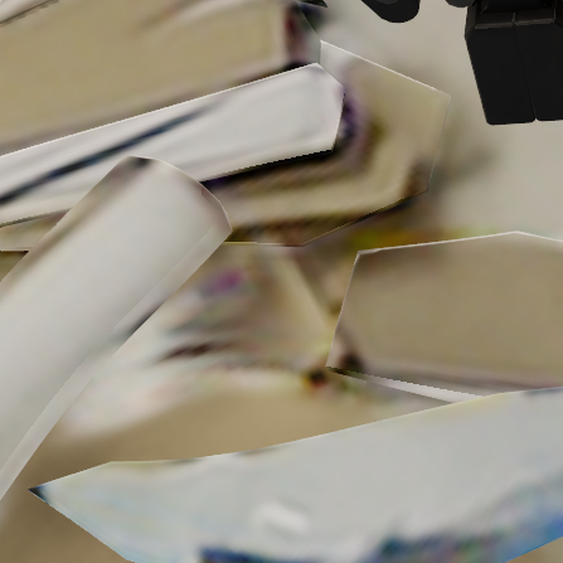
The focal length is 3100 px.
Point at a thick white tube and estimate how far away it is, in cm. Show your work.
Position in the image: (102, 252)
Edge pixels: (14, 267), (114, 353)
Size in the image = sqrt((114 - 14)^2 + (353 - 267)^2) = 132 px
True size ≈ 2.3 cm
Distance from the camera = focal length * true size / size in the image = 3100 * 2.3 / 132 = 54.0 cm
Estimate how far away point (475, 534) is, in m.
0.487
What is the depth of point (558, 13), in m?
0.437
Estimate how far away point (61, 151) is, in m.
0.585
